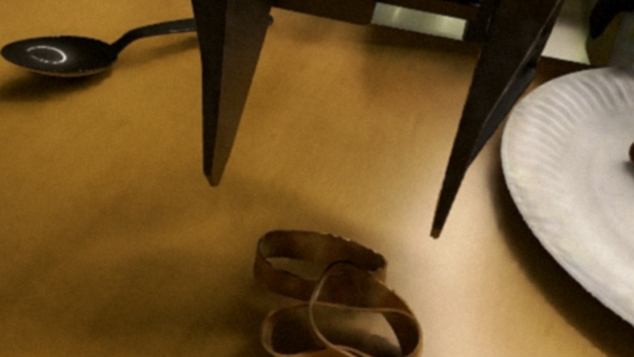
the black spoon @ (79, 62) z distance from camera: 0.359 meters
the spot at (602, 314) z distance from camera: 0.246 meters
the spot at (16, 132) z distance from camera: 0.313 meters
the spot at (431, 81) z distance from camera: 0.371 meters
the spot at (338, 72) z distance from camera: 0.373 meters
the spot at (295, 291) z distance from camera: 0.237 meters
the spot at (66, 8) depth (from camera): 0.411 meters
